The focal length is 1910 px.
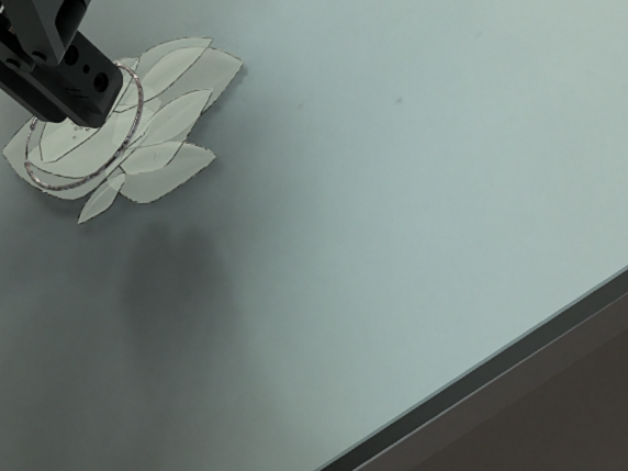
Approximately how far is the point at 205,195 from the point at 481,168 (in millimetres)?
101

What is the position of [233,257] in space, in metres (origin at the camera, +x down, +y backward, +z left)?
(0.007, -0.590, 0.025)

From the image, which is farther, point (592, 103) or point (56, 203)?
point (56, 203)

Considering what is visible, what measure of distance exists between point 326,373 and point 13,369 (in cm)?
12.6

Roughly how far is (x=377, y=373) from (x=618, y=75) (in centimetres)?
10.8

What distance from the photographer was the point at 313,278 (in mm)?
567

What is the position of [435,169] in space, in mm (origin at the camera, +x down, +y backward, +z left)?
(-19, -562, -35)

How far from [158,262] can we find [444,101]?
106mm

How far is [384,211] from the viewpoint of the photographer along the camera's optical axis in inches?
22.24

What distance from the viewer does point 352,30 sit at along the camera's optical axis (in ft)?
2.010

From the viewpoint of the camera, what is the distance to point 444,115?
1.875ft

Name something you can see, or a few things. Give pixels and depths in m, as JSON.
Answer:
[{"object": "thin hoop bangle", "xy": [26, 164], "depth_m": 0.660}]

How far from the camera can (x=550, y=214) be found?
0.530 meters

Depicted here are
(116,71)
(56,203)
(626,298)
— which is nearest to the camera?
(626,298)

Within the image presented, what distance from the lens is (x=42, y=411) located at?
602 mm

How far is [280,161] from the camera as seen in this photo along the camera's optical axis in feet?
1.969

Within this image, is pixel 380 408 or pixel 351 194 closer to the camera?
pixel 380 408

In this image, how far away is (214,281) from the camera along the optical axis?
58.9cm
